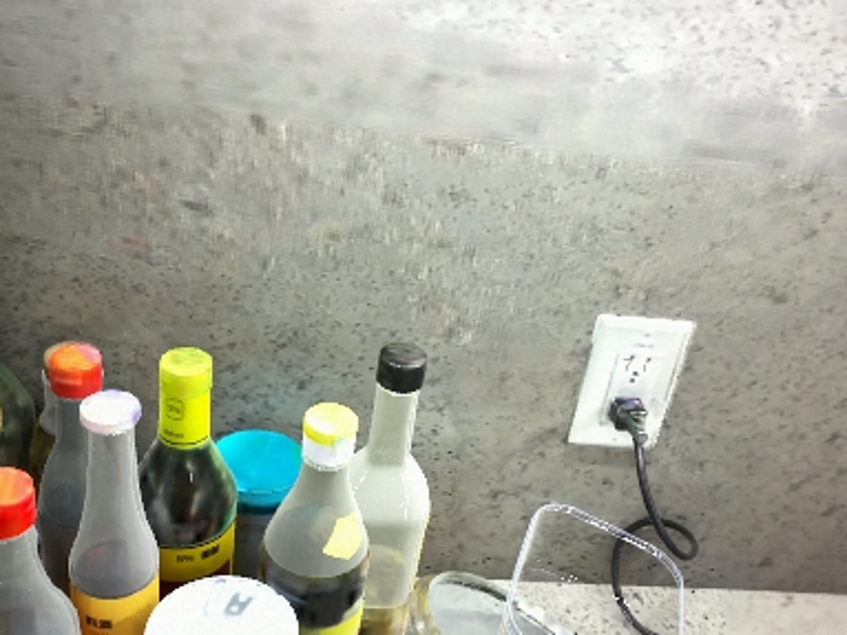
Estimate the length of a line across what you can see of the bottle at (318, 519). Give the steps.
True size ≈ 5.3 cm
Opposite edges: (274, 516), (362, 523)
Size in pixels = sqrt((362 - 274)^2 + (523 - 516)^2) = 88 px
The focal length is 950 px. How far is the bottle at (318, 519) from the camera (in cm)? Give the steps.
Depth = focal length * true size / size in pixels = 950 * 5.3 / 88 = 57.2 cm
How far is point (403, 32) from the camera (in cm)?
56.7
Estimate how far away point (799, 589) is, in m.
0.84
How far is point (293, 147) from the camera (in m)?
0.60
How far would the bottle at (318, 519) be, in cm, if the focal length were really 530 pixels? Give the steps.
Depth = focal length * true size / size in pixels = 530 * 5.3 / 88 = 31.9 cm
